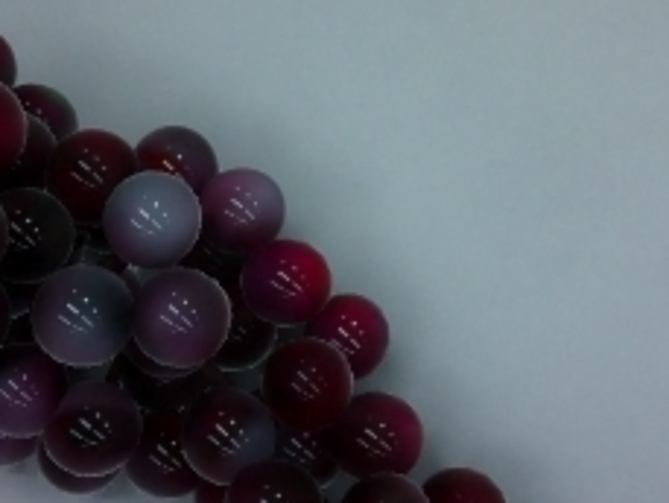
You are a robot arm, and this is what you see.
The picture puts the point at [457, 1] at a depth of 28.3 centimeters.
Seen from the camera, the point at [147, 203] lies at a depth of 20.3 centimeters.
The z-distance from the camera to the point at [287, 83] is 27.5 centimeters.
The camera sees the point at [150, 448] at a depth of 22.1 centimeters.
Relative to the camera, the point at [366, 24] sits at a depth of 28.1 centimeters.
The point at [366, 24] lies at a distance from the point at [74, 375] of about 11.0 centimeters.
The point at [413, 340] lies at roughly 25.0 centimeters from the camera.
